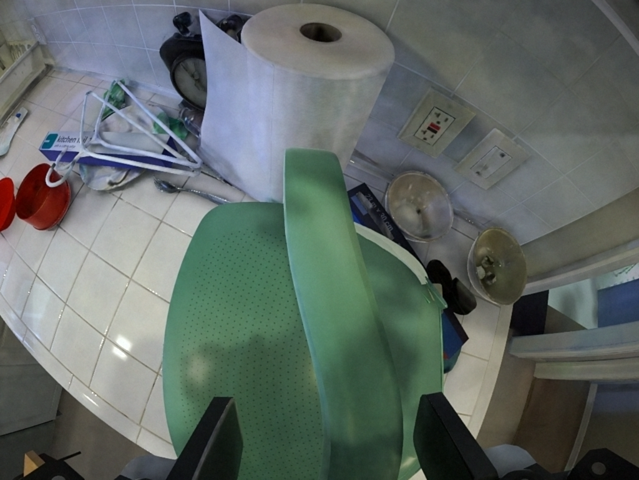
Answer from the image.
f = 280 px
- the plate at pixel x=100, y=173 range from camera: 405 millimeters
- the red container at pixel x=35, y=202 depth estimate: 354 millimeters
- the point at x=49, y=121 z distance from camera: 429 millimeters
- the bowl at pixel x=422, y=223 camera distance: 482 millimeters
- lens-to-white hangers at pixel x=82, y=152 distance: 334 millimeters
- the point at x=175, y=328 camera depth: 180 millimeters
- more distant of the point at x=228, y=307 / the point at x=186, y=153: the point at x=186, y=153
